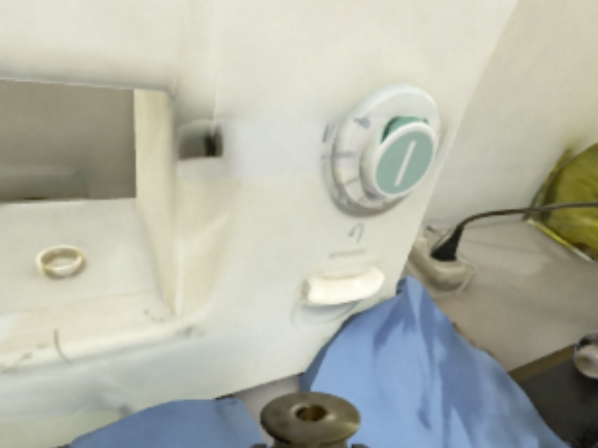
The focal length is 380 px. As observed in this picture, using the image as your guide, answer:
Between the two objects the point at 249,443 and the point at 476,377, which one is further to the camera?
the point at 476,377

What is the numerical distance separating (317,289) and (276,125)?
3.95 inches

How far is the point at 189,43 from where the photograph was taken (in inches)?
5.35

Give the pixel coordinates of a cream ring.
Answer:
(47,255)

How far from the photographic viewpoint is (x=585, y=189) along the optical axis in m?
0.56

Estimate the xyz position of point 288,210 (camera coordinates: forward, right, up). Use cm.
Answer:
(19.0, -0.6, 0.6)

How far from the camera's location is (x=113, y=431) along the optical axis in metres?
0.19

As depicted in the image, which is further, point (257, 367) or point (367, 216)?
point (257, 367)

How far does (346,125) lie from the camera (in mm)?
172

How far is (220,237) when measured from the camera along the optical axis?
0.18m

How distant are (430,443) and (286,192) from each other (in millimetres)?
184

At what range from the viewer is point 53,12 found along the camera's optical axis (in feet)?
0.38

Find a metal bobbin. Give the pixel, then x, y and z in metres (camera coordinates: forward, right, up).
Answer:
[325,429], at (0.071, 0.005, -0.039)

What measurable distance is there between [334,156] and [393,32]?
5.6 cm

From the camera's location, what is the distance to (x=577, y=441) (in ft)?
0.92

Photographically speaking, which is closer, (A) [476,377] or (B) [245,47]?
(B) [245,47]

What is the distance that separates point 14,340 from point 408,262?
0.36 m

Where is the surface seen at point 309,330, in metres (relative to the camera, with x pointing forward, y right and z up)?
(0.257, 0.007, -0.072)

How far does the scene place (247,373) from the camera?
0.828 feet
